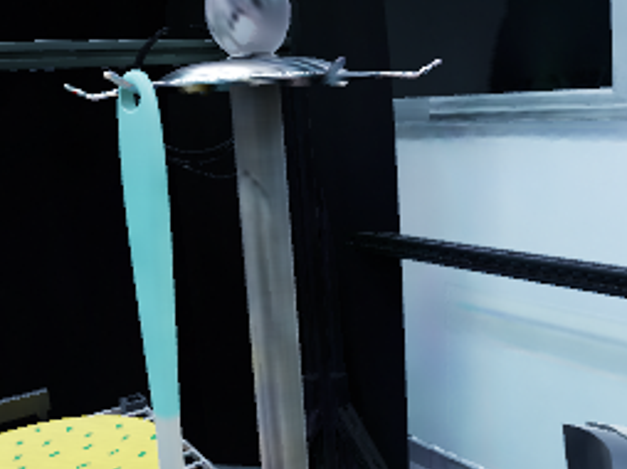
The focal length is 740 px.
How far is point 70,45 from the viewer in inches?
49.57

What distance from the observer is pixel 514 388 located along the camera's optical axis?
5.473 ft

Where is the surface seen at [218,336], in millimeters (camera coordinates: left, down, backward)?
(214, 236, -1771)

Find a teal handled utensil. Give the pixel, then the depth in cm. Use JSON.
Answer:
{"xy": [144, 176], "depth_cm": 22.8}

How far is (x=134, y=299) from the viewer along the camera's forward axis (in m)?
1.69

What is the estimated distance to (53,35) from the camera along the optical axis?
1499 millimetres

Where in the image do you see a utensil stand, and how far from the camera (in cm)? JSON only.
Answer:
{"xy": [255, 13], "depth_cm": 25.7}

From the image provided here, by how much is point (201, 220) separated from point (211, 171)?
0.12 metres

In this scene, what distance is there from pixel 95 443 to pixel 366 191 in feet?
3.37

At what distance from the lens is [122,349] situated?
167.1 cm

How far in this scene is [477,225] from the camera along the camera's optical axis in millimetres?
1690

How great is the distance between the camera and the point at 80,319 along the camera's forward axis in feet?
5.25

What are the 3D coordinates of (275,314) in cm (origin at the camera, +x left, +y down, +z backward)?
(1.3, 3.0, -28.1)

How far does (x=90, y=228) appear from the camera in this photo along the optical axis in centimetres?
161.9
